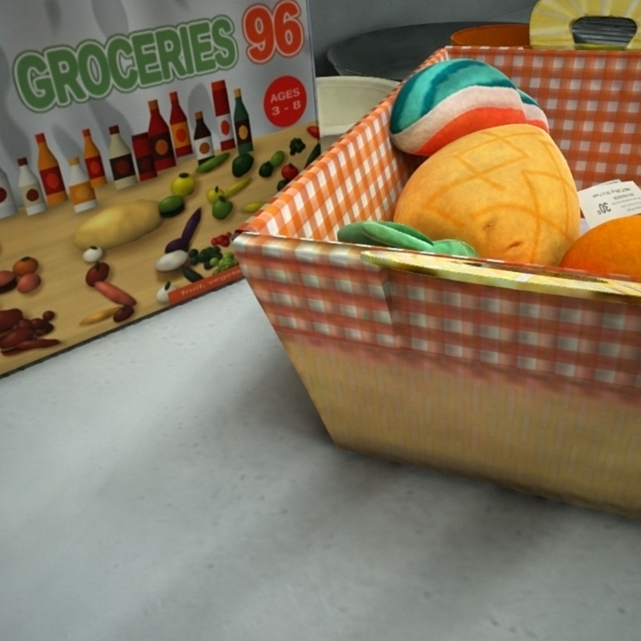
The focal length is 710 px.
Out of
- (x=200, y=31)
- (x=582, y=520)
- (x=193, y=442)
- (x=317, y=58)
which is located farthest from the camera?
(x=317, y=58)

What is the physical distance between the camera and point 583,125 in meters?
0.395

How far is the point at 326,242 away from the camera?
0.206 meters

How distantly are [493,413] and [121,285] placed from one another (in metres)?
0.204

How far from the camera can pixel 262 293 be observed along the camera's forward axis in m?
0.226

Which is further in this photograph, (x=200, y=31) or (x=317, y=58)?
(x=317, y=58)

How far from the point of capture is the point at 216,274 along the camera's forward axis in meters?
0.384

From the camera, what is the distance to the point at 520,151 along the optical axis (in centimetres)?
28.4

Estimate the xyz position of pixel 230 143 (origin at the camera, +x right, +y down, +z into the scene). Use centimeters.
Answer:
(-4.6, -9.0, 36.0)

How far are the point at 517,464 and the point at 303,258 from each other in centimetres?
10.4

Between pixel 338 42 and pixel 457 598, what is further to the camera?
pixel 338 42

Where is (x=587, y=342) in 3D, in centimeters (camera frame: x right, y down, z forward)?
(7.3, 0.6, 19.3)

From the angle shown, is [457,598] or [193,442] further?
[193,442]

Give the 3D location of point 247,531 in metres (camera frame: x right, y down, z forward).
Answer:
(-0.025, 0.073, 0.244)

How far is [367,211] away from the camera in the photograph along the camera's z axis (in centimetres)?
29.6

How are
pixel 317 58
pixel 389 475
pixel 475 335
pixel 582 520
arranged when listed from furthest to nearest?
1. pixel 317 58
2. pixel 389 475
3. pixel 582 520
4. pixel 475 335

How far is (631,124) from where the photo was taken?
0.386 metres

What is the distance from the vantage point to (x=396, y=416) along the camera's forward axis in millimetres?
247

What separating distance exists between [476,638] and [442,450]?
0.213ft

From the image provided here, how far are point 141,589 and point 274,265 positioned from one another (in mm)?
112

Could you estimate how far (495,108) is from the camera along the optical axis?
0.328 meters

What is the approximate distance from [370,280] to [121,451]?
0.139 metres

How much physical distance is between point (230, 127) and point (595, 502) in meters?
0.241
